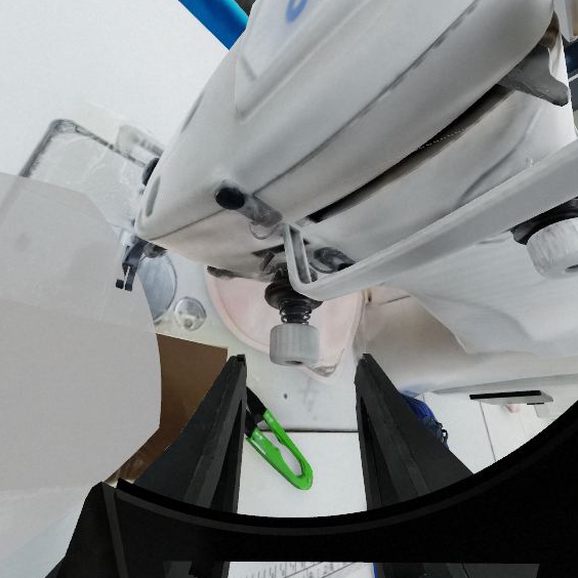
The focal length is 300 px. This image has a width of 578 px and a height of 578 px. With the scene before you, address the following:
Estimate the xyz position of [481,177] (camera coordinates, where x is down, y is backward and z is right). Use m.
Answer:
(-0.028, -0.073, 0.049)

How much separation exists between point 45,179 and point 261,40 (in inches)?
6.92

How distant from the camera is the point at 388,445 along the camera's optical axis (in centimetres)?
7.4

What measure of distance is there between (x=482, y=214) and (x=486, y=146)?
3.0 cm

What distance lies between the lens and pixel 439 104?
58 millimetres

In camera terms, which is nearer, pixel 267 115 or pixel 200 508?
pixel 200 508

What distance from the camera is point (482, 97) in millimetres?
63

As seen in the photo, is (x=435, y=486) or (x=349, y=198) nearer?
(x=435, y=486)

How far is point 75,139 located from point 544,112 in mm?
250

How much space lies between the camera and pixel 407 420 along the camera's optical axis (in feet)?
0.254

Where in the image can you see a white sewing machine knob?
(577, 245)

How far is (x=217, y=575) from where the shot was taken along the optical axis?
0.277ft

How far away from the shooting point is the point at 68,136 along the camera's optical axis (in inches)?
7.73

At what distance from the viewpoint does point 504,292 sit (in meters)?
0.135

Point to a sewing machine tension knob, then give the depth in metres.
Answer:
[285, 341], 0.107 metres

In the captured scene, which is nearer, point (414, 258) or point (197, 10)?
point (414, 258)

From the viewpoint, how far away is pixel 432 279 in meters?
0.124

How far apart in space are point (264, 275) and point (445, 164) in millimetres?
79

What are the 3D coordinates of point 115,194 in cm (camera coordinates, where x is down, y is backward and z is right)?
(-6.7, -20.9, -12.1)
